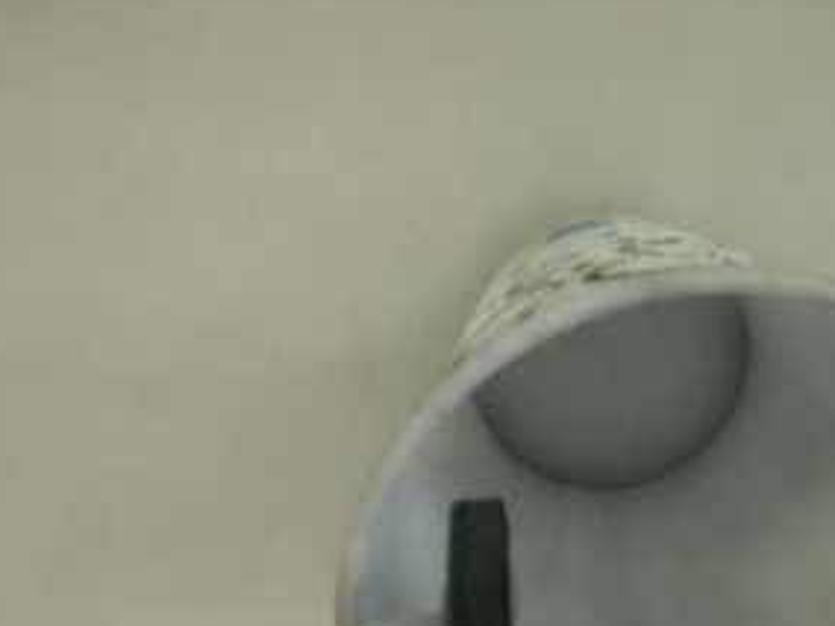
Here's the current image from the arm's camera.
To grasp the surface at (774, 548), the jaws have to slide right.
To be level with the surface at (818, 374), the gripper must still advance fifty-one millimetres.
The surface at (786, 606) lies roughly forty-seven millimetres from the fingertips.
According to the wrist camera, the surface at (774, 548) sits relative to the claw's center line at twenty-two millimetres down.
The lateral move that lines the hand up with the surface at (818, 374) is thirty millimetres to the right.
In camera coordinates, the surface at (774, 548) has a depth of two hundred twenty-two millimetres.
